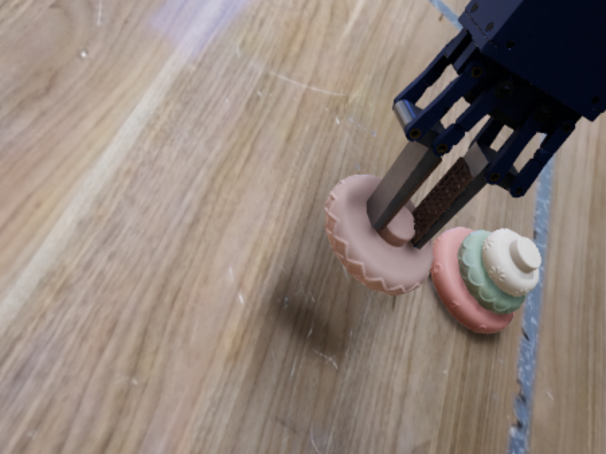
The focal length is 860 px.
Question: the point at (303, 292) further than 90 cm from cam
Reply YES or NO.
Answer: NO

Question: the depth at the point at (571, 301) in cm?
Answer: 75.6

Question: Quick one: depth of the point at (394, 176) in cm?
Answer: 47.4

Question: How much distance lies between the point at (508, 376) and the point at (394, 176), point to point in cm?
Answer: 25.0

Question: What distance separates the point at (105, 384) from the camera in cm?
Answer: 43.8

